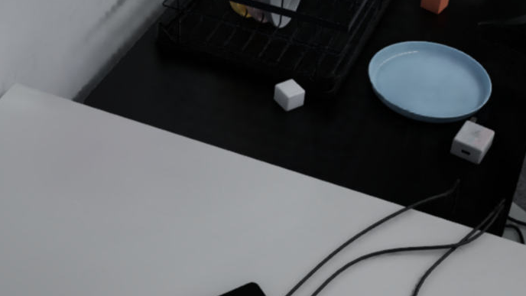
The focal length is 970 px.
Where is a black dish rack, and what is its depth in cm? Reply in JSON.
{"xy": [319, 28], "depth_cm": 154.9}
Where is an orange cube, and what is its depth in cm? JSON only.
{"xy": [434, 1], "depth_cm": 161.4}
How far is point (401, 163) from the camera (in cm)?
133.0
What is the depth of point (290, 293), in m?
1.024
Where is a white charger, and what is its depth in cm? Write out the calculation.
Location: (473, 146)
Edges: (458, 132), (487, 151)
Apparent size = √((487 - 458)² + (151 - 132)²) = 35 px
Real size ≈ 4.7 cm
Distance = focal length · real size / apparent size = 970 · 4.7 / 35 = 130.3 cm
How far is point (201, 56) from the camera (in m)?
1.473
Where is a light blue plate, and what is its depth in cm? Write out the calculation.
Location: (430, 96)
Edges: (368, 67), (489, 97)
Apparent size = √((489 - 368)² + (97 - 67)²) = 125 px
Real size ≈ 18.3 cm
Distance = focal length · real size / apparent size = 970 · 18.3 / 125 = 142.0 cm
